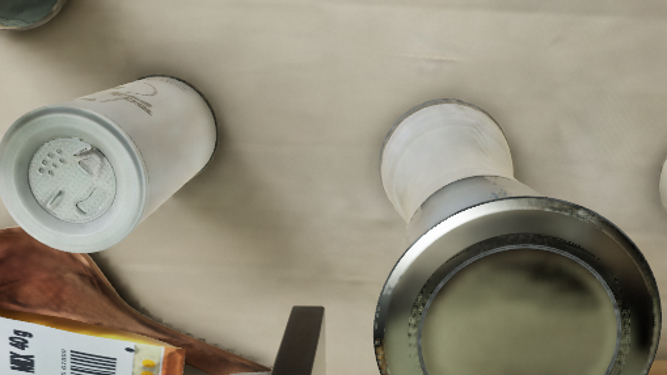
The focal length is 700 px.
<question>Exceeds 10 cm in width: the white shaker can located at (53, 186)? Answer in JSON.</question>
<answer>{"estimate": false}</answer>
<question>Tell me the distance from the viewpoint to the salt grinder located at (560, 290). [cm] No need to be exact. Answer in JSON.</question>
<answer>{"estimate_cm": 15}</answer>
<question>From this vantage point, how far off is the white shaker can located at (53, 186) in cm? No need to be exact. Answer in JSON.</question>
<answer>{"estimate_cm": 23}</answer>
